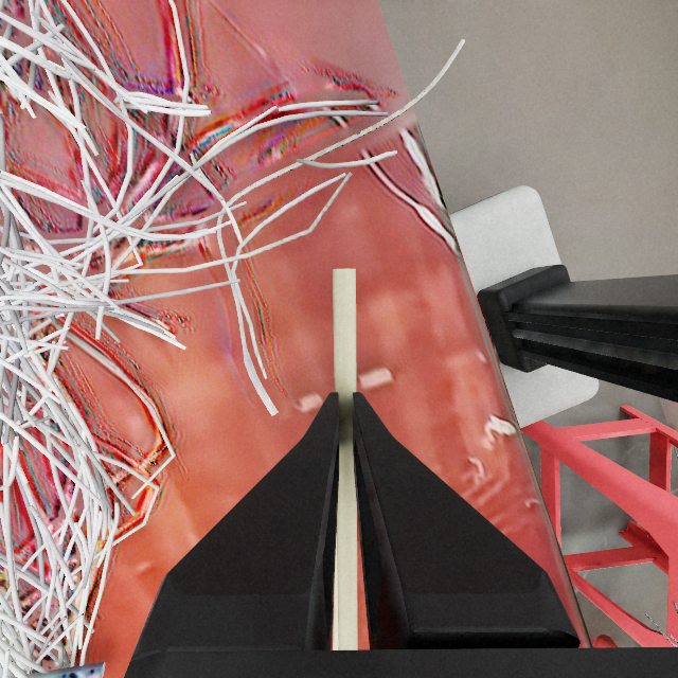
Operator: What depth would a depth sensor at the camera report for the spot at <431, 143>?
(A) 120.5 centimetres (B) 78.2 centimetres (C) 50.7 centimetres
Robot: (B) 78.2 centimetres
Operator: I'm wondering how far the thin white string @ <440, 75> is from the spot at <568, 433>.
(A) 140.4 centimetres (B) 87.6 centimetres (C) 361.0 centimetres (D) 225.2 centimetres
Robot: (B) 87.6 centimetres
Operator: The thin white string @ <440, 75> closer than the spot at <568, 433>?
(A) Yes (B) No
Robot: (A) Yes
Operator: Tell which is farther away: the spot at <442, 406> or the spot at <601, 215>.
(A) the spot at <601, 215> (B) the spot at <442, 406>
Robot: (A) the spot at <601, 215>
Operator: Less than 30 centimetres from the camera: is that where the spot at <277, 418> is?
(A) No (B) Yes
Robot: (B) Yes
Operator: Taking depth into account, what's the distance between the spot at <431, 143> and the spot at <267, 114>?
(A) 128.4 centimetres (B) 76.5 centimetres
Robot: (B) 76.5 centimetres
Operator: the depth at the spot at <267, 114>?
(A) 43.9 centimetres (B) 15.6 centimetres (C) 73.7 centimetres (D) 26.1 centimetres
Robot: (B) 15.6 centimetres
